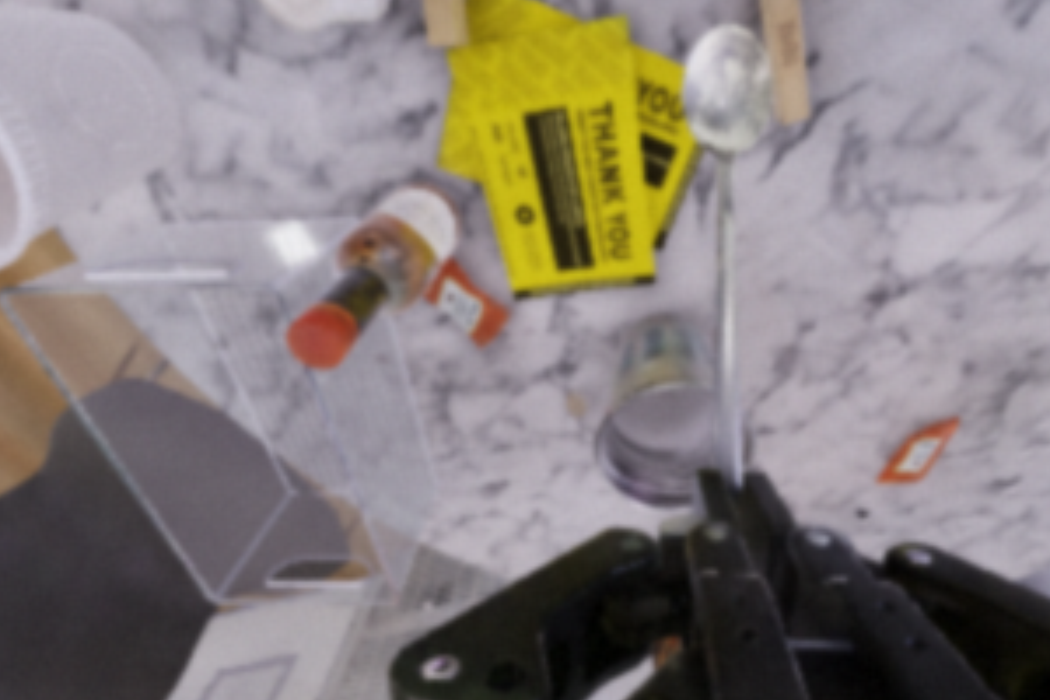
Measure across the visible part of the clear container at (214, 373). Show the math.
Actual size ≈ 28.1 cm
Endpoints: (165, 224), (292, 605)
Apparent size = √((292 − 165)² + (605 − 224)²) = 402 px
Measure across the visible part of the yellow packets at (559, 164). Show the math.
Actual size ≈ 10.1 cm
Endpoints: (483, 179), (640, 149)
Apparent size = √((640 − 483)² + (179 − 149)²) = 160 px
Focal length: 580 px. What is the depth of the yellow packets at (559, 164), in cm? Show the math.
Distance from the camera = focal length × actual size / apparent size = 580 × 10.1 / 160 = 36.6 cm
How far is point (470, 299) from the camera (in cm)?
41.2
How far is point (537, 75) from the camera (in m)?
0.333
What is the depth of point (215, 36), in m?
0.332
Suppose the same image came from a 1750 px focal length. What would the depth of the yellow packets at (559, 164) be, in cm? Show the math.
Distance from the camera = focal length × actual size / apparent size = 1750 × 10.1 / 160 = 110.5 cm
